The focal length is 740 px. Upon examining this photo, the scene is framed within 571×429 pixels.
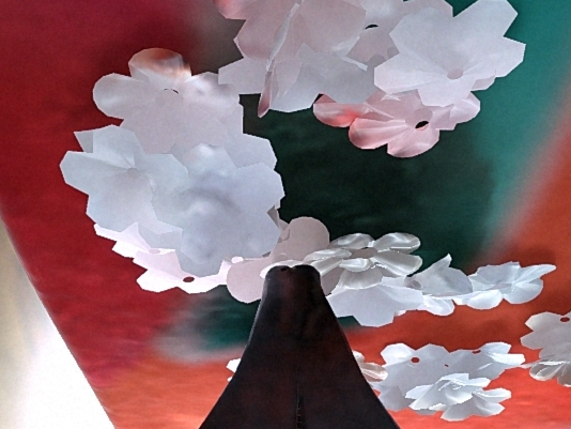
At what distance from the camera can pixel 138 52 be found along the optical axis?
0.344ft

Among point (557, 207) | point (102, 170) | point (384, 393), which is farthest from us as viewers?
point (384, 393)

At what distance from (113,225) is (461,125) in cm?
6.1

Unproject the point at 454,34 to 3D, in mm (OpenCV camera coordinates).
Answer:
(23, -24, 99)

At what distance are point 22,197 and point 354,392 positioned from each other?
75 millimetres

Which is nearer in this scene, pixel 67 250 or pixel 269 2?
pixel 269 2

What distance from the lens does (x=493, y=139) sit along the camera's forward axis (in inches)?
4.95

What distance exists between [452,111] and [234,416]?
0.06 metres

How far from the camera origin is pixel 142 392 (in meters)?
0.21

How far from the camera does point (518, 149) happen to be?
12.8 cm

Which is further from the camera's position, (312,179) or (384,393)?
(384,393)

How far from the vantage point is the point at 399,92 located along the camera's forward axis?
0.368ft

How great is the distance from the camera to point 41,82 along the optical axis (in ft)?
0.37

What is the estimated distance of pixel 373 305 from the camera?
0.16 metres

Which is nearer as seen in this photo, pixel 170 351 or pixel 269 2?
pixel 269 2

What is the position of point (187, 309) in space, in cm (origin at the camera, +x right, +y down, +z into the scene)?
(-2.3, 2.2, 17.0)

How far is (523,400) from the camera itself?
219 mm

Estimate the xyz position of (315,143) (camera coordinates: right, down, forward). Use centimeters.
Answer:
(0.5, -1.2, 12.5)

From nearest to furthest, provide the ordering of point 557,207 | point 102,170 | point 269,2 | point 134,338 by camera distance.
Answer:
point 269,2 → point 102,170 → point 557,207 → point 134,338

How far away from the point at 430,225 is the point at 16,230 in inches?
3.20

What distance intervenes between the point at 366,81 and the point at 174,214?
38 millimetres

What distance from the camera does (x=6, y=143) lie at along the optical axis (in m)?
0.12
